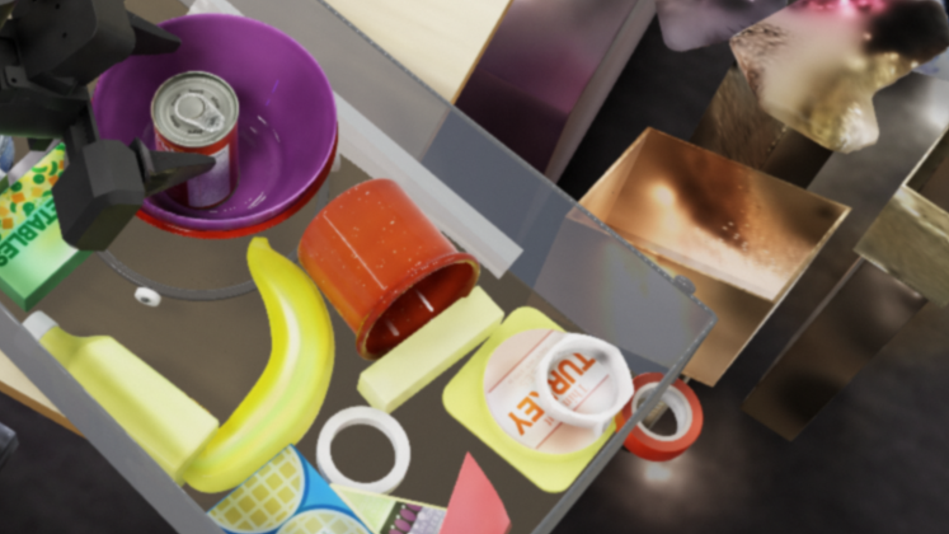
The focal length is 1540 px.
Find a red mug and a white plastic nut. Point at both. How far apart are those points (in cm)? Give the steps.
Red mug: pixel (366, 270), depth ≈ 91.5 cm
White plastic nut: pixel (609, 357), depth ≈ 94.7 cm
Offset in the image plane ≈ 16.2 cm
Depth offset = 94.7 - 91.5 = 3.2 cm
Distance = sqrt(offset in the image plane^2 + depth offset^2) = sqrt(16.2^2 + 3.2^2) = 16.5 cm
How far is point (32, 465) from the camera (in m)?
1.809
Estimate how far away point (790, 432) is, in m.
1.848
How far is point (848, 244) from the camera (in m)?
2.013
